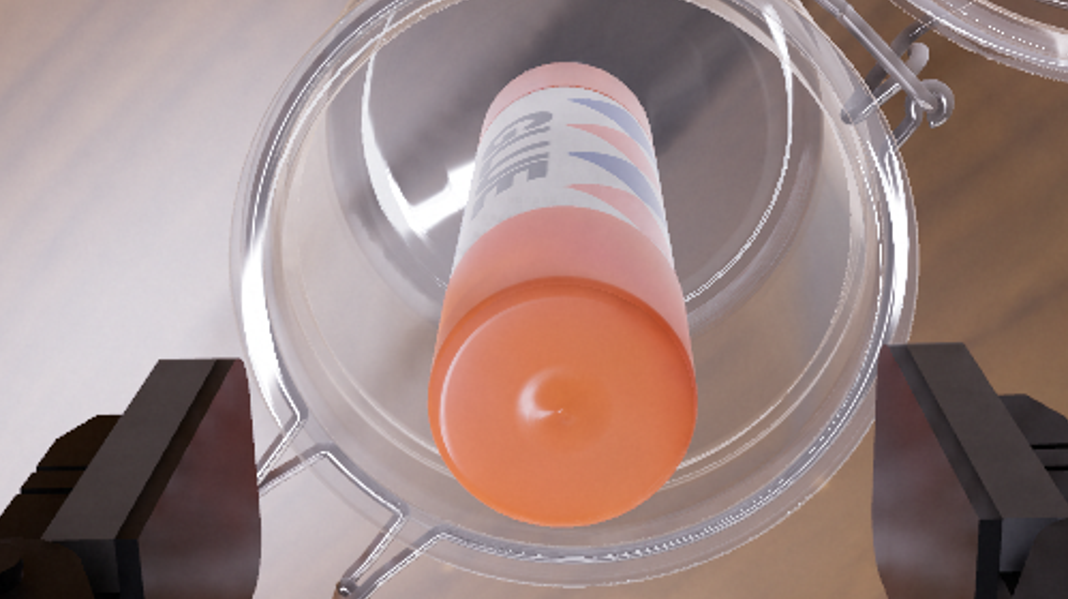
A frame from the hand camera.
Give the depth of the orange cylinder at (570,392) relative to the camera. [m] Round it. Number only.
0.17

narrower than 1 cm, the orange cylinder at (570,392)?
No.

